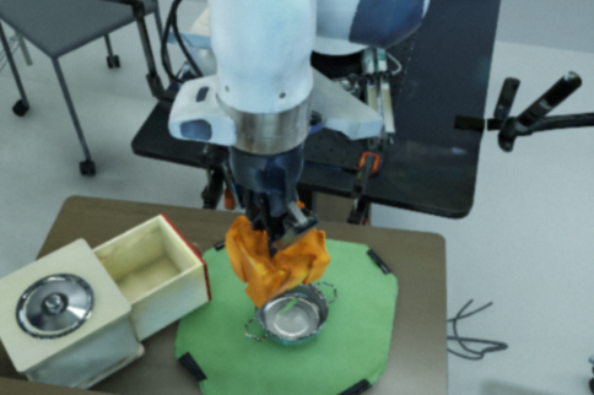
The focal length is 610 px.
(1) Compute the real length of the cream box @ x=152, y=259.
Solution: 273 mm
(2) What's the grasp width for the silver lid?
Solution: 98 mm
(3) How wide is the cream box @ x=152, y=259?
Solution: 181 mm
(4) Which is at a greater distance from the camera, the side chair @ x=61, y=22 or the silver pot?
Solution: The side chair
